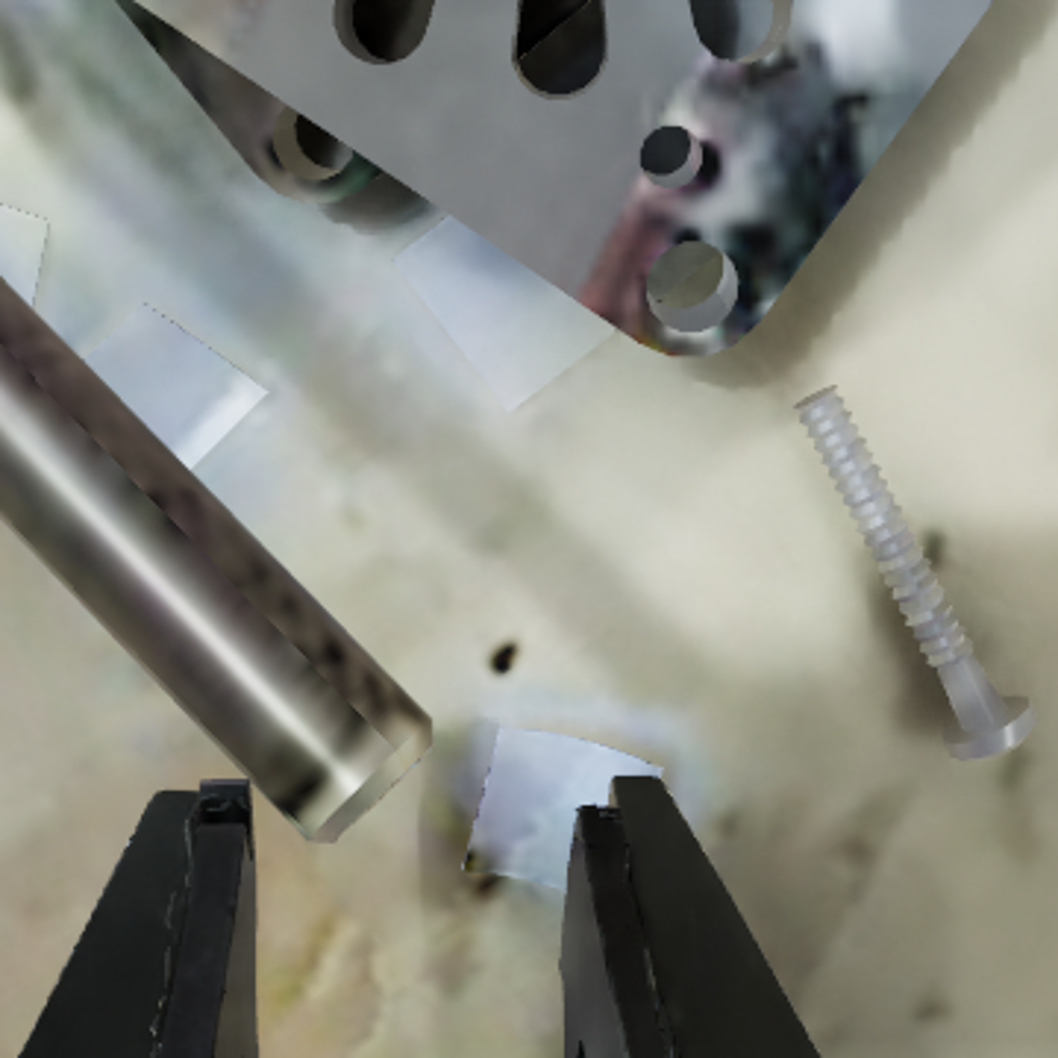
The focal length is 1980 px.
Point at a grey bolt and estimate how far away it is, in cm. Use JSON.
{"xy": [824, 418], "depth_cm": 15.0}
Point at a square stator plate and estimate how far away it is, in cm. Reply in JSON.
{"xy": [577, 186], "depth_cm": 12.8}
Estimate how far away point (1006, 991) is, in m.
0.164
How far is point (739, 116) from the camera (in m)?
0.126
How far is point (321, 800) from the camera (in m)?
0.079
